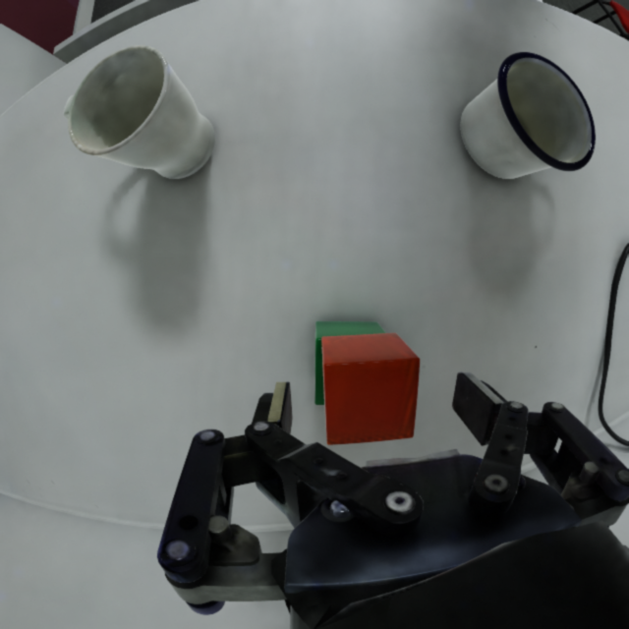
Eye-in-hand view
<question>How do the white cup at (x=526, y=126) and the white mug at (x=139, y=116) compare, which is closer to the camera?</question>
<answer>The white mug.</answer>
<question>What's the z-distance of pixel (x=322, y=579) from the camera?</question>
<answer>4.7 cm.</answer>
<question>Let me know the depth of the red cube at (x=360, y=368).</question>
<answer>15.2 cm.</answer>
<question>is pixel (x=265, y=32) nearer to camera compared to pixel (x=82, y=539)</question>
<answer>Yes.</answer>
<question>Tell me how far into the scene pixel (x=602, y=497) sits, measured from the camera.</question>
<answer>5.5 cm.</answer>
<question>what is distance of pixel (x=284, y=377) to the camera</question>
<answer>26.1 cm.</answer>
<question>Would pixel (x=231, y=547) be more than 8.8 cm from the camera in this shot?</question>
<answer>No.</answer>
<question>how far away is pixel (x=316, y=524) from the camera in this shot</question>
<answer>6.2 cm.</answer>
